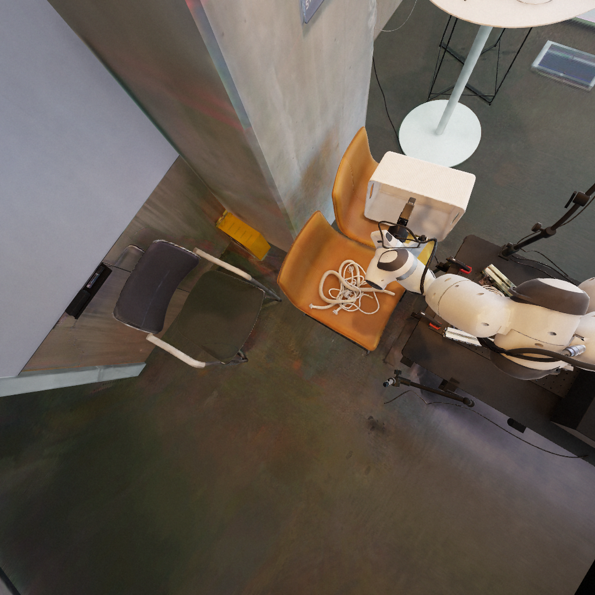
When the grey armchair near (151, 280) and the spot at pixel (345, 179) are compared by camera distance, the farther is the grey armchair near (151, 280).
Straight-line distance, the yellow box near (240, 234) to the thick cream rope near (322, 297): 0.93 m.
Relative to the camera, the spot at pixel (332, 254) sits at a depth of 1.33 m.
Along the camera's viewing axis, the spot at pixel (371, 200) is 1.32 m out.
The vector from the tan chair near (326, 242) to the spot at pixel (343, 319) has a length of 0.37 m.
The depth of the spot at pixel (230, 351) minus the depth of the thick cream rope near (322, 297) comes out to 0.31 m.
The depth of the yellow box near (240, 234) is 1.93 m.
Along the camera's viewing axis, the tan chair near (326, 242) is 1.29 m out.
